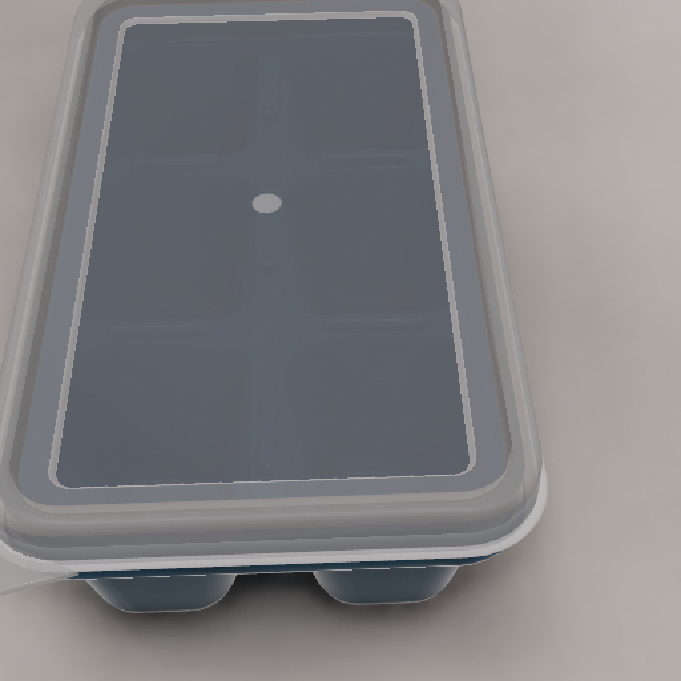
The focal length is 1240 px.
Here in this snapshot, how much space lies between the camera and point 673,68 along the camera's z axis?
0.841ft

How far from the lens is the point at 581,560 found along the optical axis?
17.7cm

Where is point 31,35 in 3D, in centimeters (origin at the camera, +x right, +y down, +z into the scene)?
(-6.7, -6.6, 26.7)

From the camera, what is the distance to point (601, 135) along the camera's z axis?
0.242 m

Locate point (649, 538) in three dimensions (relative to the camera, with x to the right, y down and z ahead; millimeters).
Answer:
(45, 28, 179)

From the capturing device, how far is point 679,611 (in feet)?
0.563

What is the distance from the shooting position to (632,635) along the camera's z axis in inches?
6.66

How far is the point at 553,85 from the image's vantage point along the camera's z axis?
253 millimetres

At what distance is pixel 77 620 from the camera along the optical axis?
17.2cm

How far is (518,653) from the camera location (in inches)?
6.60

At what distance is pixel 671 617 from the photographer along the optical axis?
171mm
